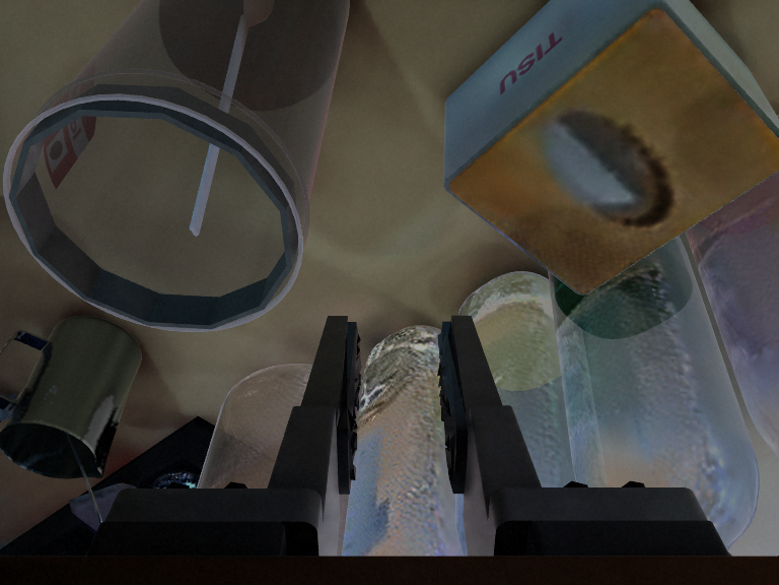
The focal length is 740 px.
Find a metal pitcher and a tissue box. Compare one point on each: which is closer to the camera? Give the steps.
Metal pitcher: at (92, 384), depth ≈ 51.6 cm
Tissue box: at (477, 102), depth ≈ 37.2 cm
Compare the depths: 37.2 < 51.6
Closer: tissue box
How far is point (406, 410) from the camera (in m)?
0.47
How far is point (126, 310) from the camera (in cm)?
26.3
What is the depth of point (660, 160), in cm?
33.4
